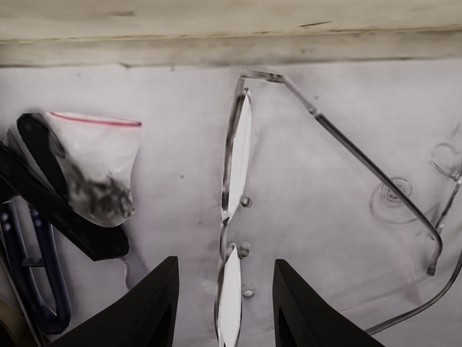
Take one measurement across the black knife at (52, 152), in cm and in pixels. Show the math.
Real size ≈ 1.4 cm
Endpoints: (36, 163), (62, 147)
Size in pixels = √((62 − 36)² + (163 − 147)²) = 31 px
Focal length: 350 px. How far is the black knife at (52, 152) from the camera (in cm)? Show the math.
Distance = focal length × real size / size in pixels = 350 × 1.4 / 31 = 15.8 cm
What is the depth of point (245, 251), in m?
0.148
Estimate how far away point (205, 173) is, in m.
0.163
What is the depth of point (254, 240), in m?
0.172
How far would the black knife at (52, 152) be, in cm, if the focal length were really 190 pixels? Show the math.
Distance = focal length × real size / size in pixels = 190 × 1.4 / 31 = 8.6 cm
